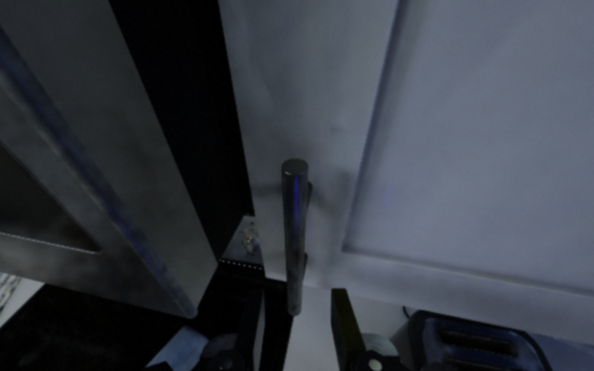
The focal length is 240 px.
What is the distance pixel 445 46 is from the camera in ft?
0.304

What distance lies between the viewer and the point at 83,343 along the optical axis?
602mm

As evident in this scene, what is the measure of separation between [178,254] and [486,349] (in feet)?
2.125

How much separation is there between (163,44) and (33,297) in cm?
100.7

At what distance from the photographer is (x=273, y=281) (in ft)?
2.380

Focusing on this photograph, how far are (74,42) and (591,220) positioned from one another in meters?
0.230

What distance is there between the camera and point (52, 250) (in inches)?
4.31

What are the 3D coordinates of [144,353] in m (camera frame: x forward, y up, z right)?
(0.586, -0.419, -0.379)

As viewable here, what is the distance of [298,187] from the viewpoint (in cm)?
10.1

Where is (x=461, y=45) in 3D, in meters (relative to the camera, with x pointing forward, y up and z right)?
(0.091, 0.052, 0.062)

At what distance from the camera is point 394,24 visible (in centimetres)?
9.1

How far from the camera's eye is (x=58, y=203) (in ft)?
0.255

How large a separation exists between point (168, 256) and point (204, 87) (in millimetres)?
84

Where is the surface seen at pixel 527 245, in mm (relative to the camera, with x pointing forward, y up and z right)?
(149, -37, 141)

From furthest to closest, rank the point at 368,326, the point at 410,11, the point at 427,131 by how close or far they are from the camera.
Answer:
1. the point at 368,326
2. the point at 427,131
3. the point at 410,11

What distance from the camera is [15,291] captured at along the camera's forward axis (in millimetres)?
697

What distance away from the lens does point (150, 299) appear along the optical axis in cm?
12.7

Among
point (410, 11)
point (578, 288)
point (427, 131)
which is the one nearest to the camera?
point (410, 11)

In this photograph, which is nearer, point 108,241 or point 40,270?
point 108,241

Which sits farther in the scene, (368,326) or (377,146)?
(368,326)

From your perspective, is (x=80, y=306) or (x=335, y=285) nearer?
(x=335, y=285)

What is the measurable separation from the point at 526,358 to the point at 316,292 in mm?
442

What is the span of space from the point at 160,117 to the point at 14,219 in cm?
7.5
